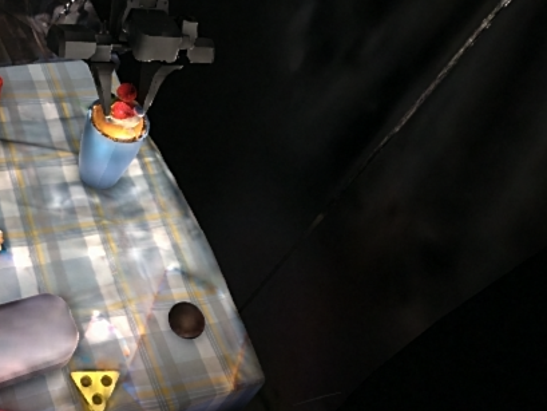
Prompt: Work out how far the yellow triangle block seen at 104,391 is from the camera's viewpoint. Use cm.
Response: The photo places the yellow triangle block seen at 104,391 at a depth of 72.1 cm.

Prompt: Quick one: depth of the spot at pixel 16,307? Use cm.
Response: The z-distance from the camera to the spot at pixel 16,307 is 69.6 cm.

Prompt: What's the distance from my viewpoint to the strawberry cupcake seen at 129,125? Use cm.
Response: The range from the camera to the strawberry cupcake seen at 129,125 is 79.2 cm.

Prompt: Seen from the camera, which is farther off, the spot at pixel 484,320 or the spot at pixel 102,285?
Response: Between the spot at pixel 484,320 and the spot at pixel 102,285, the one lying at greater depth is the spot at pixel 102,285.

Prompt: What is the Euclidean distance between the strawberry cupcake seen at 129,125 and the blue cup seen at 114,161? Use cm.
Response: Measured in 3D, the distance from the strawberry cupcake seen at 129,125 to the blue cup seen at 114,161 is 5.6 cm.

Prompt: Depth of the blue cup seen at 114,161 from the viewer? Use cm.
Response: The z-distance from the camera to the blue cup seen at 114,161 is 82.2 cm.

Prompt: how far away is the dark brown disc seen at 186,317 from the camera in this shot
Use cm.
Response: The camera depth at the dark brown disc seen at 186,317 is 81.6 cm.

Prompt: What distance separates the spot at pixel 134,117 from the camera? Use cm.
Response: Seen from the camera, the spot at pixel 134,117 lies at a depth of 79.3 cm.

